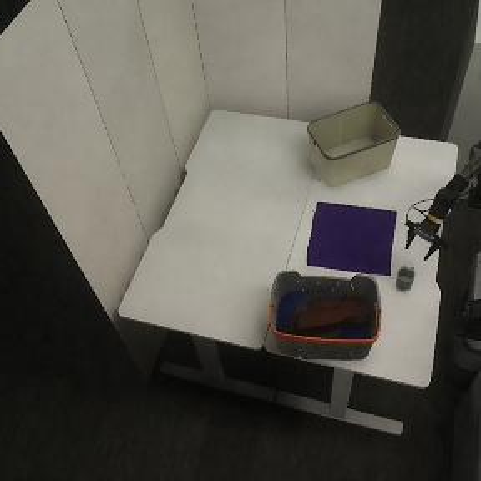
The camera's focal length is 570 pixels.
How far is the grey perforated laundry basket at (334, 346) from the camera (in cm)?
194.9
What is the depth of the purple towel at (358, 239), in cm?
231.4
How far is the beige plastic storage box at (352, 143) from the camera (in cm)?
238.3
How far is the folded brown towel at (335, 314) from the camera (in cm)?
209.8
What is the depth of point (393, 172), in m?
2.528
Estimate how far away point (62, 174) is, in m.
1.748
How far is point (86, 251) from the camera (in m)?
1.978
